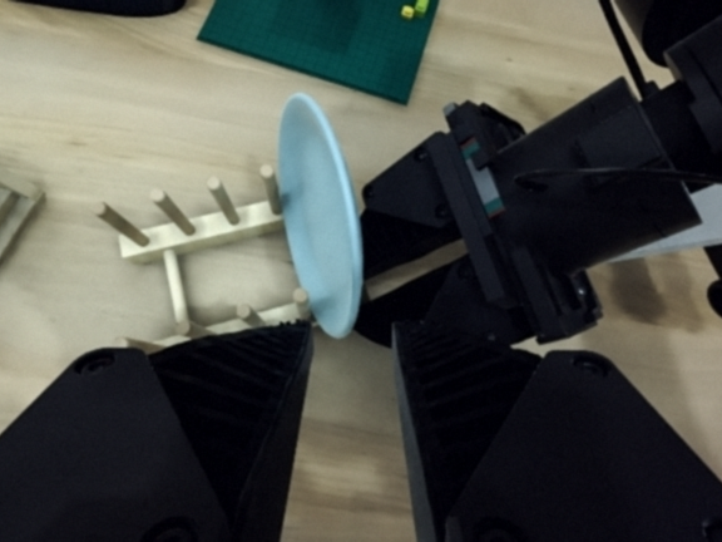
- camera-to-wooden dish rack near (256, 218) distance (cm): 24.4
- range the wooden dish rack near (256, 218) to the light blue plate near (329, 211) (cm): 7.6
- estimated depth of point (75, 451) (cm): 6.2
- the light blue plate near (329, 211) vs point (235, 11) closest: light blue plate near (329, 211)
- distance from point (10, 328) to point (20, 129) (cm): 13.1
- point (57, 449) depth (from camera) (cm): 6.2
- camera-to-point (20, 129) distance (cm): 26.4
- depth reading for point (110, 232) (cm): 25.2
